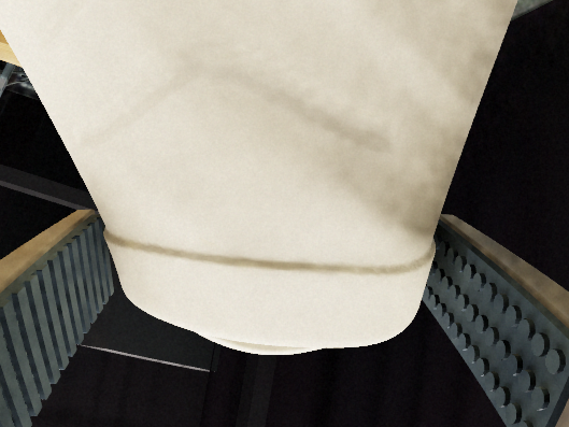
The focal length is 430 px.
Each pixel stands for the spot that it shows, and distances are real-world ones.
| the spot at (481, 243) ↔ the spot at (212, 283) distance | 5.0 centimetres |
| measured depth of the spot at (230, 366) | 143.9 centimetres |
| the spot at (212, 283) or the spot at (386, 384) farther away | the spot at (386, 384) |
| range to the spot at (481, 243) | 7.6 centimetres |
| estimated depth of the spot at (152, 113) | 5.9 centimetres |
